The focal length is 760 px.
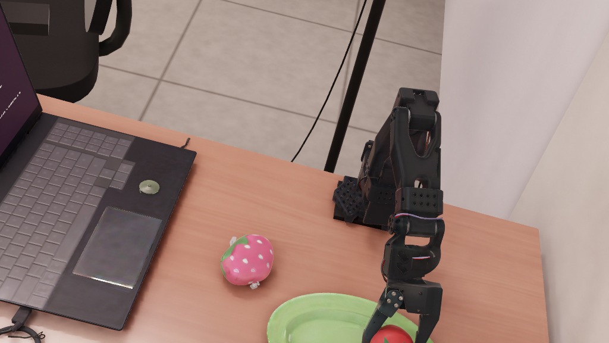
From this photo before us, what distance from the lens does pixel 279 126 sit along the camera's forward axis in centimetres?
244.3

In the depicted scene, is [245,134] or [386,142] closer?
[386,142]

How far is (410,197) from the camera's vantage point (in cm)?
89.3

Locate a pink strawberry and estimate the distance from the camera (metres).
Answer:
[252,260], 0.974 metres

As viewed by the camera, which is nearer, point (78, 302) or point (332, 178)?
point (78, 302)

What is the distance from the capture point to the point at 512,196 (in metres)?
1.48

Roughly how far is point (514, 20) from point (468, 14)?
2.474ft

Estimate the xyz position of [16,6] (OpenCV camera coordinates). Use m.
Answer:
(-0.535, -0.307, 1.420)

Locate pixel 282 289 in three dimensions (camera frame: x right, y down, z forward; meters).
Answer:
(-0.028, 0.154, 1.000)

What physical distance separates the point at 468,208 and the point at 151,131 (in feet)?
2.97

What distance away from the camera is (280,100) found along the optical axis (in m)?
2.55

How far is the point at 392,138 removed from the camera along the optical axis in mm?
924

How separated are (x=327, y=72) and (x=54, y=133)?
5.610 ft

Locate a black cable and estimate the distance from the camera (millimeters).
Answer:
[34,333], 870 millimeters

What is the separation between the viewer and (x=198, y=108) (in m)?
2.43

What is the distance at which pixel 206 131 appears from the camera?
2351 millimetres

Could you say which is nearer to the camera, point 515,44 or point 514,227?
point 514,227

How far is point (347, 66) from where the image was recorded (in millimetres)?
2781

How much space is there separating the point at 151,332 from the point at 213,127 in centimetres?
150.1
